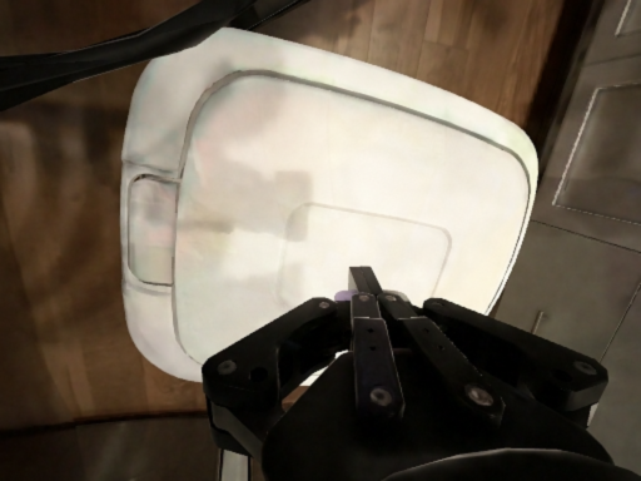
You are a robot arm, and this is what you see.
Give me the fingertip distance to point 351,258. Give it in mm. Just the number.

70

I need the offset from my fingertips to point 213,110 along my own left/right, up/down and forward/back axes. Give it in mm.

left 95, then up 103, then forward 54

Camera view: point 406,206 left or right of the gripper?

right

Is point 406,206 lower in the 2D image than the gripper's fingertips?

no

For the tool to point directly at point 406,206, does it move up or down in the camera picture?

up

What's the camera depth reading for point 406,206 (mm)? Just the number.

239

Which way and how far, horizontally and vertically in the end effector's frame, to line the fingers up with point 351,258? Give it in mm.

right 5, then down 12

